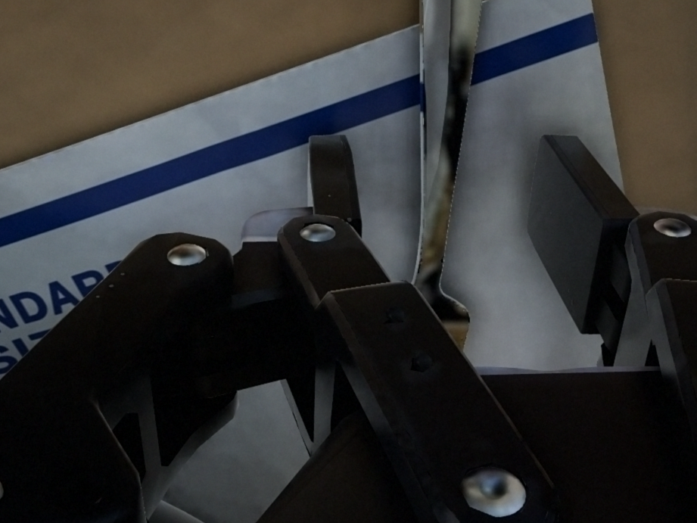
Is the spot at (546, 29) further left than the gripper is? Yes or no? No
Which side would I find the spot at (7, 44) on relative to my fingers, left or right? Left
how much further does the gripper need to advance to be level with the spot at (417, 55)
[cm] Approx. 1 centimeter
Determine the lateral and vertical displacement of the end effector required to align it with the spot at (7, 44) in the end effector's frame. 8.3 cm left and 2.4 cm up
